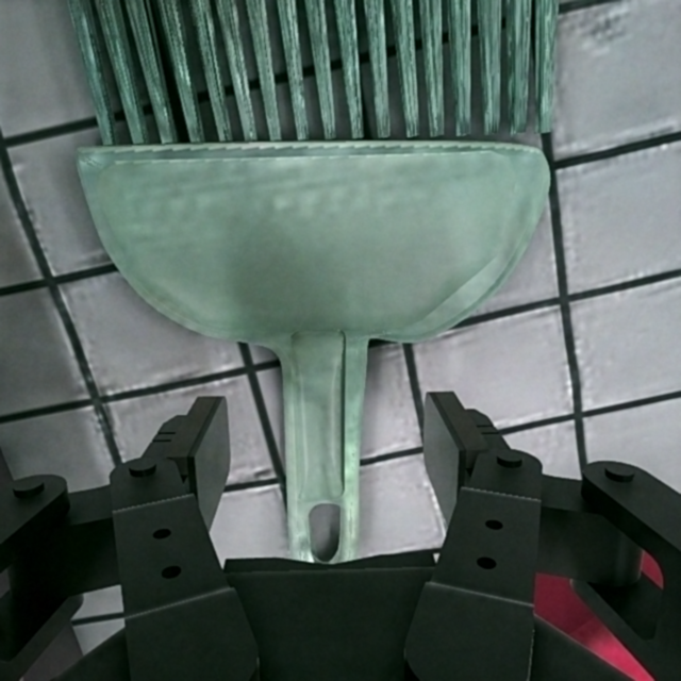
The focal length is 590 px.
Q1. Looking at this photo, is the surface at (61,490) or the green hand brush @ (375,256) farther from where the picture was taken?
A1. the green hand brush @ (375,256)

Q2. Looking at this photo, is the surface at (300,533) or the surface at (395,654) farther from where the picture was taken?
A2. the surface at (300,533)

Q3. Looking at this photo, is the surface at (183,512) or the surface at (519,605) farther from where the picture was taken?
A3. the surface at (183,512)

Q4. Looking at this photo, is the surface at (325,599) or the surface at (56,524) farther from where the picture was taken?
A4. the surface at (56,524)

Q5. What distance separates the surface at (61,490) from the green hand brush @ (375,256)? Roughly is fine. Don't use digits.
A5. nine centimetres

